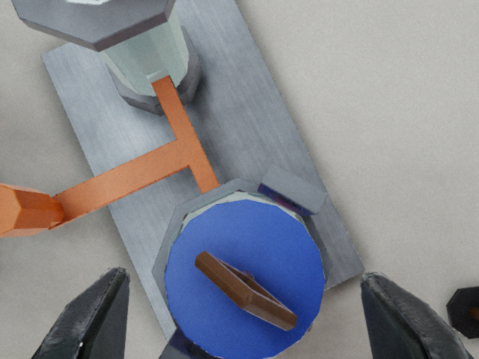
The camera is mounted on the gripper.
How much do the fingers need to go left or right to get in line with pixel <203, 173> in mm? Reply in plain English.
15 mm left.
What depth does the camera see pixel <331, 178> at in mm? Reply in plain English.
240 mm.
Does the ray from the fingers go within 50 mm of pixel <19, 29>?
no
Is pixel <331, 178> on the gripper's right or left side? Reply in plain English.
Right!
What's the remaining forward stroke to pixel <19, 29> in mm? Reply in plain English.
170 mm more.
